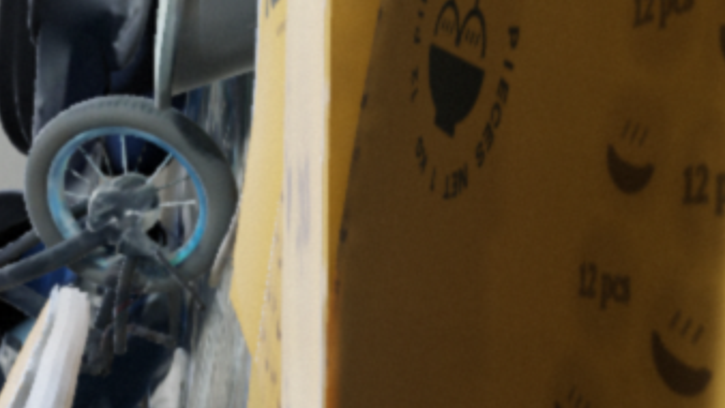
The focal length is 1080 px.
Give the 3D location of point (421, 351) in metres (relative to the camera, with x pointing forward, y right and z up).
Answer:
(0.340, 0.018, -0.045)

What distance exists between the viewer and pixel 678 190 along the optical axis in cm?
20.6

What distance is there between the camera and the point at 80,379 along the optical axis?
1998 millimetres

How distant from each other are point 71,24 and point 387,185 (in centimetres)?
161.1

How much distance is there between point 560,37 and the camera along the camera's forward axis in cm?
25.7

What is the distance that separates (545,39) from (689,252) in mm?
81

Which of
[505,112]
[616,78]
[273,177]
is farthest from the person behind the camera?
[273,177]

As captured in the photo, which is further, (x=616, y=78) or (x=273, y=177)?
(x=273, y=177)

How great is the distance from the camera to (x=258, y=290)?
0.674m

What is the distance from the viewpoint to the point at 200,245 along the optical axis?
157.7 cm

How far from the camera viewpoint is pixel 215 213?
154.1 centimetres

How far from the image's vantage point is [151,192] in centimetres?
154.4

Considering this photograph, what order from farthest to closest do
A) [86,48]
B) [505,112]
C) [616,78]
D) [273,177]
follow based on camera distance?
[86,48] → [273,177] → [505,112] → [616,78]

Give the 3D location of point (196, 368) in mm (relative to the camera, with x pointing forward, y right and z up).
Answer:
(1940, -299, -292)

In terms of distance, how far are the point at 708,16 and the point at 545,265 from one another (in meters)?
0.077

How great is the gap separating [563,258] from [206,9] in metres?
1.023

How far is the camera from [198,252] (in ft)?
5.183

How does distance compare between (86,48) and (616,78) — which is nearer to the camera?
(616,78)

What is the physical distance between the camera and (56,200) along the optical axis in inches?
62.48

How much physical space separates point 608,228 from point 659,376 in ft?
0.113

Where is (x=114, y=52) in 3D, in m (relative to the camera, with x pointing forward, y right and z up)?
(1.933, -0.453, 0.276)

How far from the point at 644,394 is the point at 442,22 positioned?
168 mm
